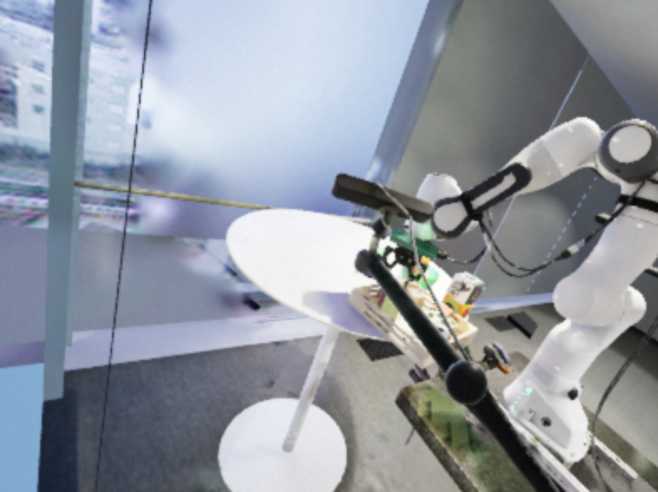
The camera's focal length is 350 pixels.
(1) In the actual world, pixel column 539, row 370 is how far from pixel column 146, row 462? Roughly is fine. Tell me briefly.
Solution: I get 159 centimetres.
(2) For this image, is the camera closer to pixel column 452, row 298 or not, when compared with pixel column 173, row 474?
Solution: yes
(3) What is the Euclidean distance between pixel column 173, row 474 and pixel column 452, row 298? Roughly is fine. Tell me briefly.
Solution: It comes to 136 centimetres.
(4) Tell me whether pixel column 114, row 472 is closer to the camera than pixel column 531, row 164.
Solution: no
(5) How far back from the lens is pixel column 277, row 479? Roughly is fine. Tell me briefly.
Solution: The depth is 158 centimetres.
